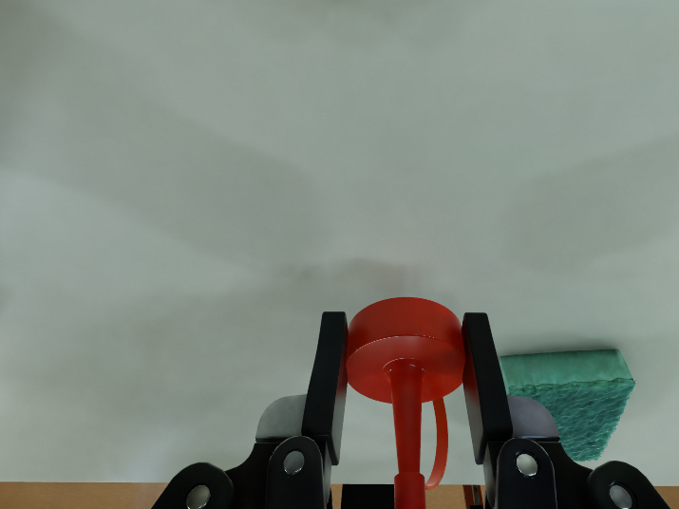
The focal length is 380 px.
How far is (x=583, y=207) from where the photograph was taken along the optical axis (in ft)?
0.425

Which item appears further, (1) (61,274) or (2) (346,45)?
(1) (61,274)

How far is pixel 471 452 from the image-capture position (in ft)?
0.865

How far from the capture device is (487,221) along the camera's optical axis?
13.9 centimetres

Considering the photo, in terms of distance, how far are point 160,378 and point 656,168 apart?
0.255 metres

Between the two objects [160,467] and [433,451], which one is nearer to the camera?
[433,451]

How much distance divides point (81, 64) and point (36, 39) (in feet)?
0.038

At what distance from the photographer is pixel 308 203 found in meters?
0.143

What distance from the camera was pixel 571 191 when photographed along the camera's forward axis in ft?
0.412

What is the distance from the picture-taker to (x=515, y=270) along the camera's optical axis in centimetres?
15.3

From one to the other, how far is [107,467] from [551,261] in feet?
1.082

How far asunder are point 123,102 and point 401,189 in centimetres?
9.4

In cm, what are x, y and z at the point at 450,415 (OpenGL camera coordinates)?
(7.0, -9.7, -23.4)

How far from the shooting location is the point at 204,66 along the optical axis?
0.376 ft

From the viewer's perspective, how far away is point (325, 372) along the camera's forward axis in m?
0.109

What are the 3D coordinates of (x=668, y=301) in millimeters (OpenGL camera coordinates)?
(152, -22, -156)

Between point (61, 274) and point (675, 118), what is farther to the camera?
point (61, 274)
